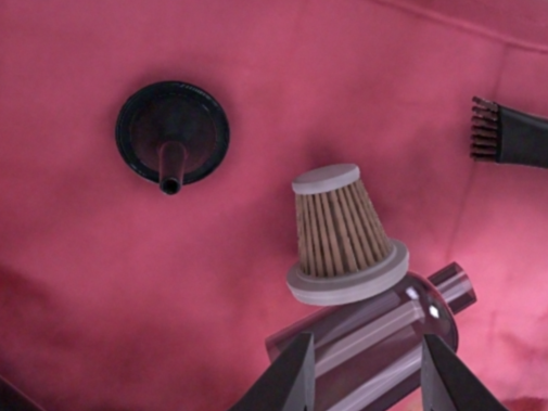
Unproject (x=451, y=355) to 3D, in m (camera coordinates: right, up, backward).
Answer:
(0.034, -0.028, -0.092)

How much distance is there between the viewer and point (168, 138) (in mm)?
173

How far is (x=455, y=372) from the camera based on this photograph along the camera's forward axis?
0.085 m

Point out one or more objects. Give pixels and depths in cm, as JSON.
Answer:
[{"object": "beige pleated filter", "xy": [338, 215], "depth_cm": 18.4}, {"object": "black cone nozzle", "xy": [158, 118], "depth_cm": 17.8}]

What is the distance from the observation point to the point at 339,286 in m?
0.182

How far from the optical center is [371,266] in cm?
18.6

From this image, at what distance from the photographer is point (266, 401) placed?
7.9 centimetres

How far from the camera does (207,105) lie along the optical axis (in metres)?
0.189

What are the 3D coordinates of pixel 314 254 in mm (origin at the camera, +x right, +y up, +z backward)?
(17, -18, -191)

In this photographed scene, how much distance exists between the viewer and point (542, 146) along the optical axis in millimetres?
202

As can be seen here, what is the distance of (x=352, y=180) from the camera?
18.6cm

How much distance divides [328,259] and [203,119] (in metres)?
0.069
